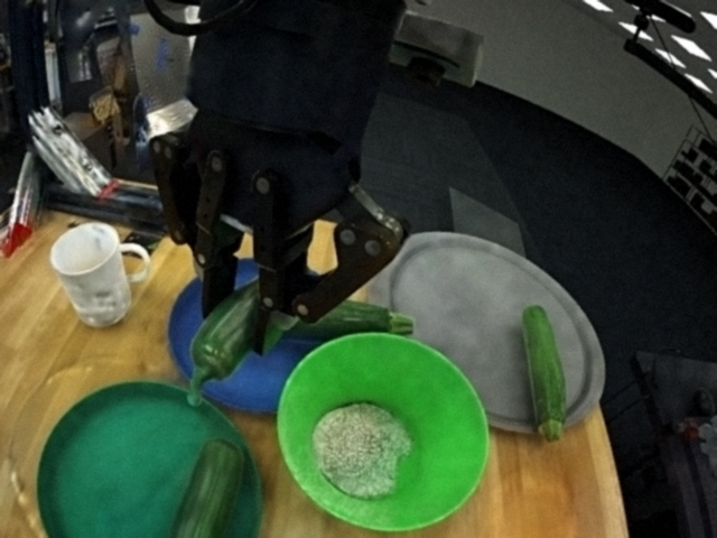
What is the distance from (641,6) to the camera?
32.9cm

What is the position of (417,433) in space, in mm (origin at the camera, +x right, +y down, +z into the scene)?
(53, 148, 295)

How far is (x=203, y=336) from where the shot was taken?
16.6 cm

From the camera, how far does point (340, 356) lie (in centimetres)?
28.5

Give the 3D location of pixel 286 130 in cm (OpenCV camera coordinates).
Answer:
(-2.3, -4.4, 10.5)

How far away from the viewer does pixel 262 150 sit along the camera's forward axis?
0.130 m

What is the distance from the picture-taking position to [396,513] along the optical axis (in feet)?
0.690

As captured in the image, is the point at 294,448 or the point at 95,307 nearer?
the point at 294,448

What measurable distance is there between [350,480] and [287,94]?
0.885 feet

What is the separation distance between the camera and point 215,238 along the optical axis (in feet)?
0.523

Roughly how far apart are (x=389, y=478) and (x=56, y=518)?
0.276 m

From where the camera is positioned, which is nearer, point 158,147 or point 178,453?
point 158,147

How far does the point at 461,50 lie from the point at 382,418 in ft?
0.932

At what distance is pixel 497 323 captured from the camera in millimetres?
428

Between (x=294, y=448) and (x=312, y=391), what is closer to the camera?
(x=294, y=448)

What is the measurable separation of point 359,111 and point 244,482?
10.36 inches

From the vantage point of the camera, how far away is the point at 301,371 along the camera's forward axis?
0.841 ft
